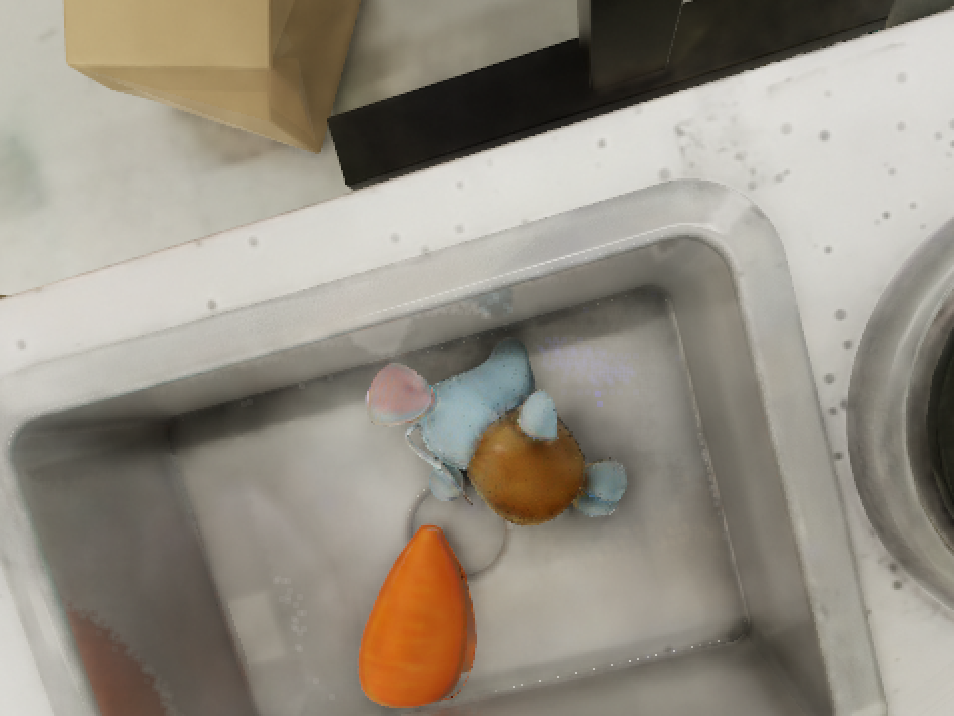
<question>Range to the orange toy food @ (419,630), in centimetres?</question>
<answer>Approximately 26.3 centimetres.</answer>
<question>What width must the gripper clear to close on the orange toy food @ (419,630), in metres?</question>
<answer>My estimate is 0.042 metres.</answer>
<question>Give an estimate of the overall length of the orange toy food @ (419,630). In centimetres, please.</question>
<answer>It comes to about 6.8 centimetres.</answer>
